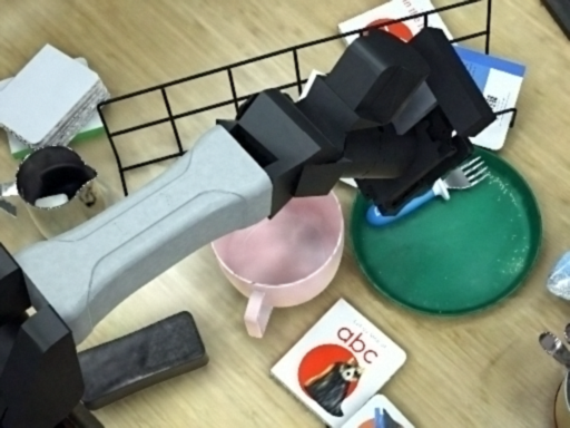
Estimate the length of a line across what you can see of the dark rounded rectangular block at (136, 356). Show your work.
Physical size ≈ 5.4 cm
Edges: (128, 334), (149, 387)
Size in the image = √((149 - 128)² + (387 - 334)²) = 57 px
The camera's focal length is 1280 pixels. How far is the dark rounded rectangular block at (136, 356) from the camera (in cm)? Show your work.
Depth = focal length · physical size / size in the image = 1280 · 5.4 / 57 = 121.3 cm
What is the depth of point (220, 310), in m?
1.255
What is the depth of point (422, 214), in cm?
127.3
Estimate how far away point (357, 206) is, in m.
1.270
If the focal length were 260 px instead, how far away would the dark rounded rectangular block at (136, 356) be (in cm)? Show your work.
Depth = focal length · physical size / size in the image = 260 · 5.4 / 57 = 24.6 cm
